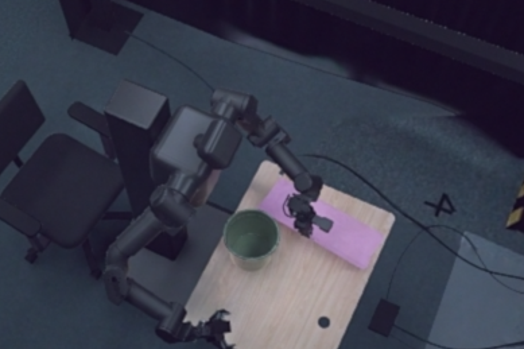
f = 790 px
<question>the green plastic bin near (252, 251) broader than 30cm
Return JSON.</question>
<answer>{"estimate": false}</answer>
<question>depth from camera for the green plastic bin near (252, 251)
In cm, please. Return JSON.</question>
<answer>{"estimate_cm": 321}</answer>
